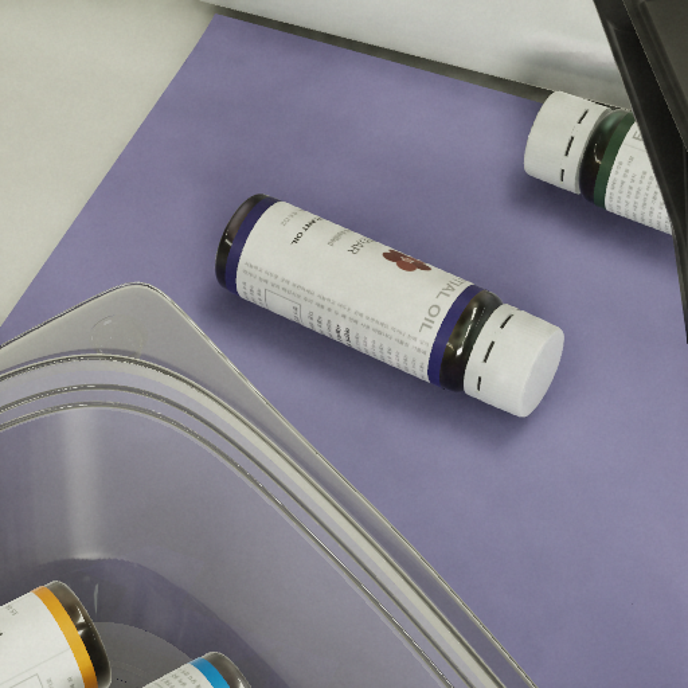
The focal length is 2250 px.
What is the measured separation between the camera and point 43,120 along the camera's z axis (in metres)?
0.560

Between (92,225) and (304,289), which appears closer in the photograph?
(304,289)

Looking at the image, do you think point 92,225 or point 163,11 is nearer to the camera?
point 92,225

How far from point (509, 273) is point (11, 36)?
0.491 feet

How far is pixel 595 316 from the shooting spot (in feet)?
1.694

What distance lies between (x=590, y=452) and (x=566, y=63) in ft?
0.376

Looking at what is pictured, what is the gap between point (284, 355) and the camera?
50.8cm

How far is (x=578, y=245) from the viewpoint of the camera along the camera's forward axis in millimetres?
531

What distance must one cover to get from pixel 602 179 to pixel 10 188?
0.142 meters

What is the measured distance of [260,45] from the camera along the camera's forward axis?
0.575 meters

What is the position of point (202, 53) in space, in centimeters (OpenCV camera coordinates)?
(-3.6, -7.4, 57.4)

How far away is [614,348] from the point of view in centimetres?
51.0

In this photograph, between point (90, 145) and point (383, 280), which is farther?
point (90, 145)

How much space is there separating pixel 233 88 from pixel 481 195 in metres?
0.072

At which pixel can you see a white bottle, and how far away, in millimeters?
(352,312), 493 millimeters

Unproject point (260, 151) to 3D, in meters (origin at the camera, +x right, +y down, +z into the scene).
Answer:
(-0.021, -0.047, 0.551)

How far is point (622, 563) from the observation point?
471mm

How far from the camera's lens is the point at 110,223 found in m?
0.535
